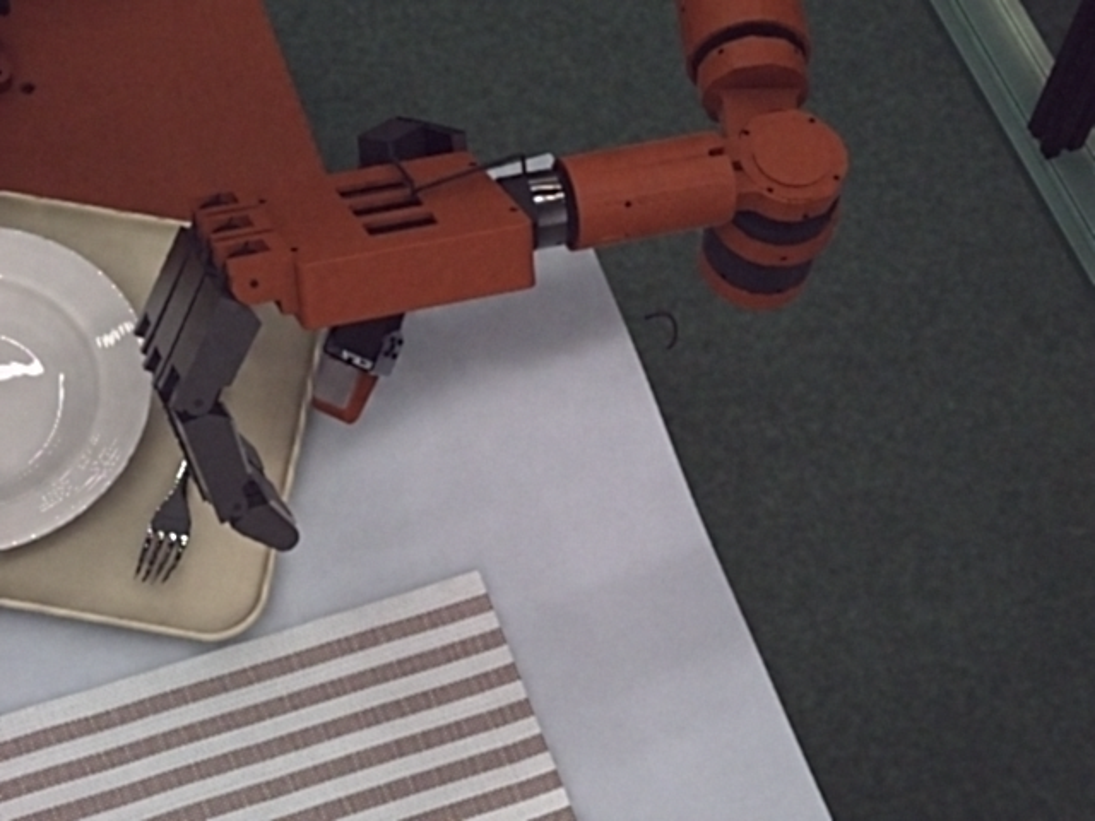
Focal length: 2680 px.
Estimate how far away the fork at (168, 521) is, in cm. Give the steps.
Real size ≈ 2.4 cm
Opposite edges: (152, 516), (191, 529)
Size in pixels = √((191 - 152)² + (529 - 516)²) = 41 px
Distance from the camera = focal length × real size / size in pixels = 2680 × 2.4 / 41 = 156.9 cm
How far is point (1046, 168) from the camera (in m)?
2.464
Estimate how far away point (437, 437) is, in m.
1.596
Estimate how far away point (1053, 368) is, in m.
2.389
